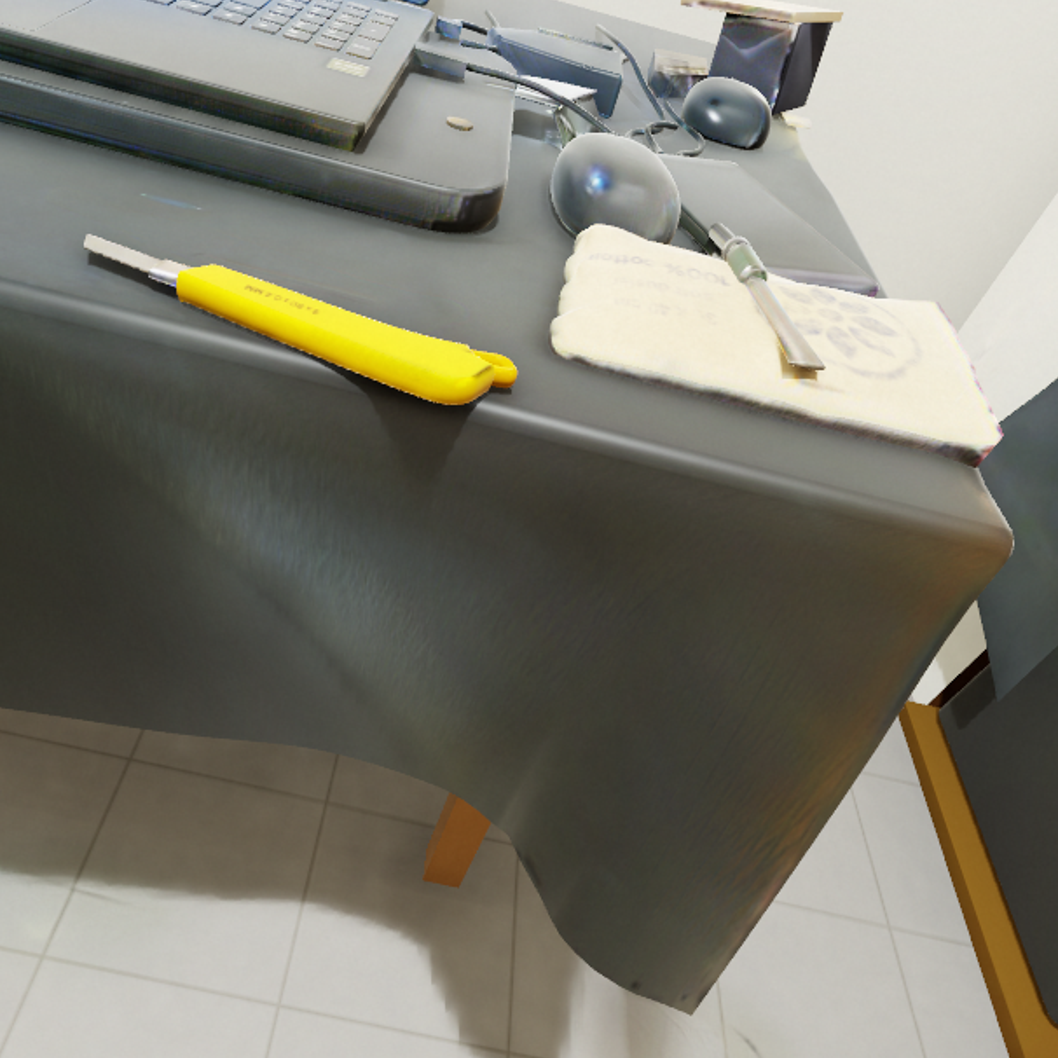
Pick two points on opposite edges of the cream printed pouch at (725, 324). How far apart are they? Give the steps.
Actual span: about 17.7 cm
Edge pixels: (564, 283), (982, 391)
Span in pixels = sqrt((982 - 564)^2 + (391 - 283)^2) = 432 px
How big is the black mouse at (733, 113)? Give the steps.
Actual span: about 5.9 cm
Edge pixels: (686, 97), (771, 126)
Span in pixels = sqrt((771 - 686)^2 + (126 - 97)^2) = 90 px
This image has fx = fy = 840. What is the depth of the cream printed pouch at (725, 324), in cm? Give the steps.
Depth = focal length * actual span / span in pixels = 840 * 17.7 / 432 = 34.4 cm
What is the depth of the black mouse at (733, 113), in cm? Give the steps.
Depth = focal length * actual span / span in pixels = 840 * 5.9 / 90 = 55.1 cm
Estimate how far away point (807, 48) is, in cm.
59.6
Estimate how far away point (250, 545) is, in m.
0.375
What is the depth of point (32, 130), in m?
0.367
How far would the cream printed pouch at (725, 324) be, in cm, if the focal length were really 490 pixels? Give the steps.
Depth = focal length * actual span / span in pixels = 490 * 17.7 / 432 = 20.1 cm
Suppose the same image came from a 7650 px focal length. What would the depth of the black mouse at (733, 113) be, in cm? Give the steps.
Depth = focal length * actual span / span in pixels = 7650 * 5.9 / 90 = 501.5 cm
